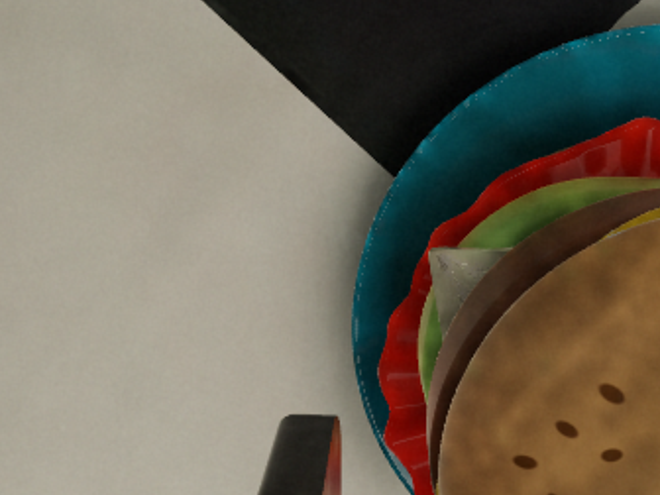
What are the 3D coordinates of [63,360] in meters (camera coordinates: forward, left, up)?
(0.226, 0.045, -0.019)

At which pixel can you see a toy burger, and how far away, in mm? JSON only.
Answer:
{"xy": [578, 411], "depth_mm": 148}

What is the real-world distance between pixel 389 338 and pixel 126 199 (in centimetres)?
5.2

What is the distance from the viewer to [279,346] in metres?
0.221

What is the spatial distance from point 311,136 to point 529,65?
0.037 meters

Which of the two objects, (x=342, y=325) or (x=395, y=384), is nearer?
(x=395, y=384)

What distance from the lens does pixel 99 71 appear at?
20.9 centimetres

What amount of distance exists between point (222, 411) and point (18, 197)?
0.162 feet

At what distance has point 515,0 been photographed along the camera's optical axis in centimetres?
19.9

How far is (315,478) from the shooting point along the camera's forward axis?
138 mm

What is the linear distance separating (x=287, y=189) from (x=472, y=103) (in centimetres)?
3.5

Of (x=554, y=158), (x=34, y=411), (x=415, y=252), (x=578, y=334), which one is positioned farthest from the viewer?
(x=34, y=411)

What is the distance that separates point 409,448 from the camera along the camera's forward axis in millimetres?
200

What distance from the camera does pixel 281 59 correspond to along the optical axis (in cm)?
20.5

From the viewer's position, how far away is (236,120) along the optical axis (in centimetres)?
20.9

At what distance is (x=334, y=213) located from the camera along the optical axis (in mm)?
212

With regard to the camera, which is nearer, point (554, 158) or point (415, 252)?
point (554, 158)

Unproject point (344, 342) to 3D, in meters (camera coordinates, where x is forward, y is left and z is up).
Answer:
(0.219, -0.002, -0.016)
